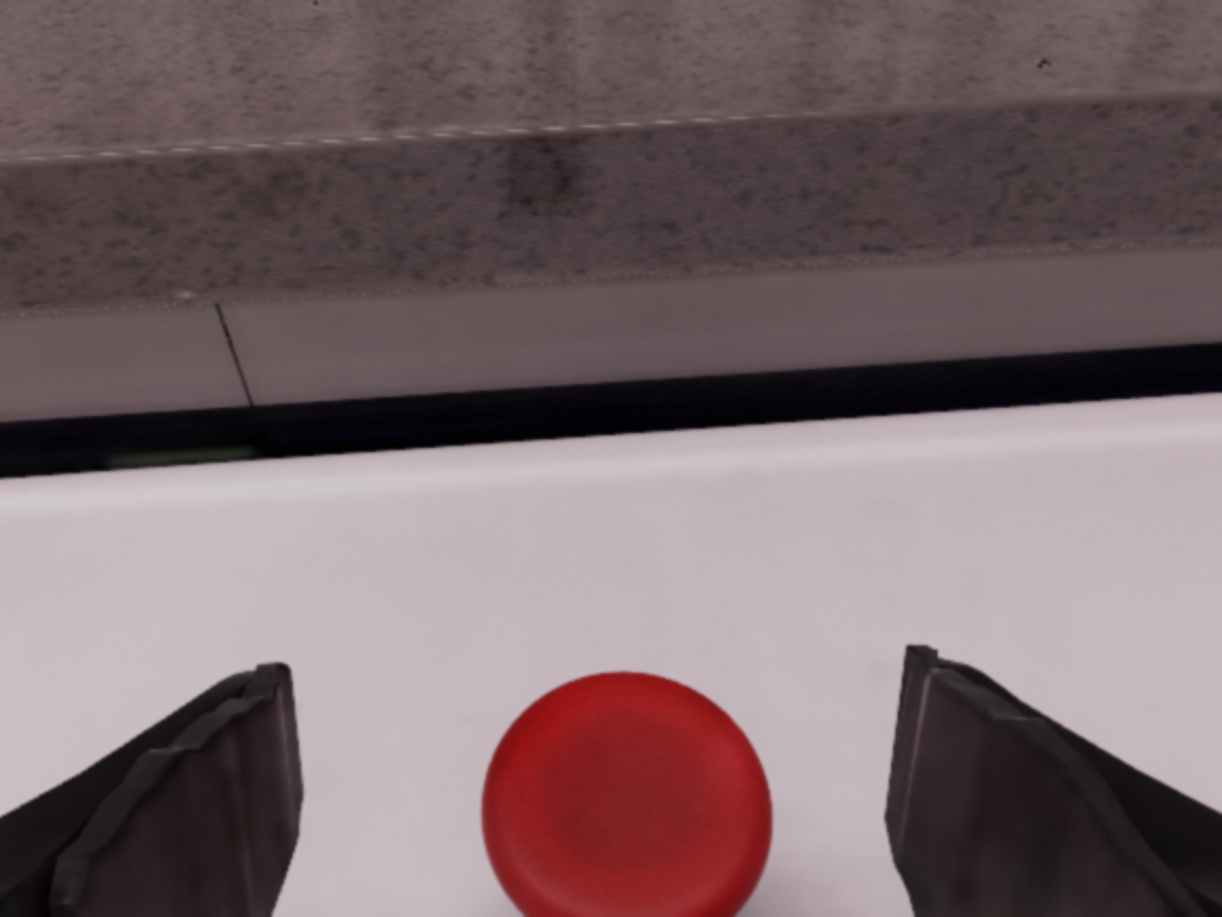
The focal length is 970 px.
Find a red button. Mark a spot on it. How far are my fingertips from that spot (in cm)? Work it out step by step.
Where the fingertips would meet: pixel (589, 715), depth ≈ 12.1 cm
Red button: pixel (578, 780), depth ≈ 12.4 cm
Forward = object depth − fingertip depth = 12.4 − 12.1 = 0.3 cm
Right of the fingertips ≈ -0.1 cm
Down from the fingertips ≈ 0.9 cm
Distance = √(forward² + right² + down²) = √(0.3² + (-0.1)² + 0.9²) = 1.0 cm
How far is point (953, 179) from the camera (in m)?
0.222
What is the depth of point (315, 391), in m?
0.277
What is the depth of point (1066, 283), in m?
0.268
